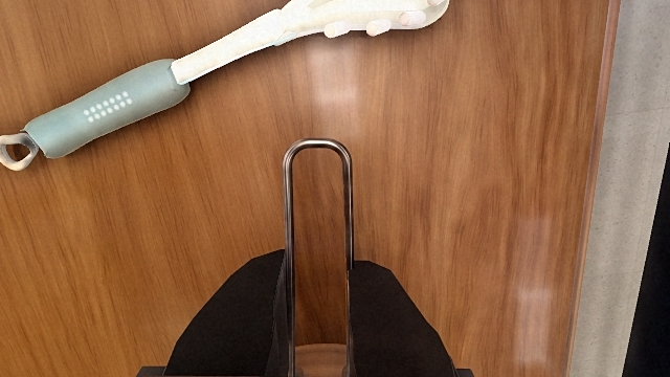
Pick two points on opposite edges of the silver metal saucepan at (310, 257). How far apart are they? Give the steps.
True size ~ 1.7 cm
Edge pixels: (285, 258), (353, 256)
Apparent size = sqrt((353 - 285)**2 + (258 - 256)**2) = 68 px
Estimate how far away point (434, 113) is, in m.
0.131
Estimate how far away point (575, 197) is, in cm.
14.3
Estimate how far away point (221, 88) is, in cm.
12.6
